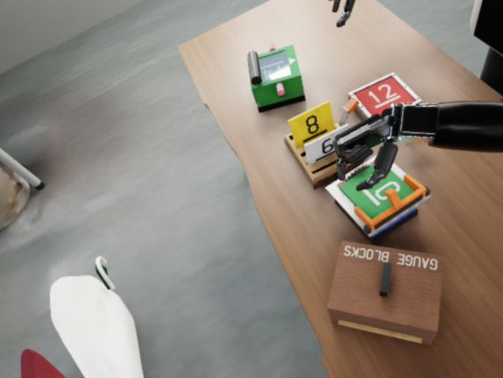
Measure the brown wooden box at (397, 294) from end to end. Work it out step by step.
Actual size ≈ 18.3 cm
Opposite edges: (332, 285), (439, 301)
Size in the image = √((439 − 332)² + (301 − 285)²) = 108 px
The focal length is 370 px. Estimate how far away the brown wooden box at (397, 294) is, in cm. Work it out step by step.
Depth = focal length × actual size / size in the image = 370 × 18.3 / 108 = 62.7 cm
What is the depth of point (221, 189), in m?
1.995
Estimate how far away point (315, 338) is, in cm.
148.3
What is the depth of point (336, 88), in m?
1.100
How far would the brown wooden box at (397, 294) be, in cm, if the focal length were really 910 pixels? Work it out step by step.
Depth = focal length × actual size / size in the image = 910 × 18.3 / 108 = 154.2 cm
